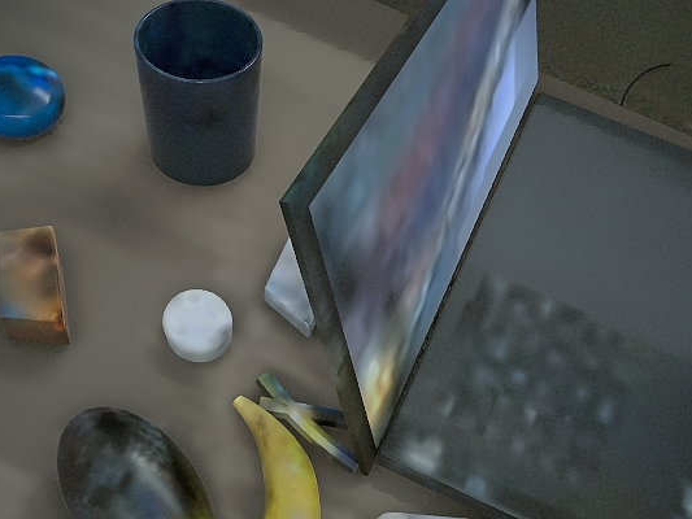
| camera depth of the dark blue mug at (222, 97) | 558 mm |
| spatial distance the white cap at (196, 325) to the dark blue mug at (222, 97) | 146 mm |
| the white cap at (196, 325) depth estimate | 545 mm |
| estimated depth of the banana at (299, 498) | 491 mm |
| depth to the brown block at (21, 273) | 534 mm |
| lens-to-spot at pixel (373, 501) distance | 523 mm |
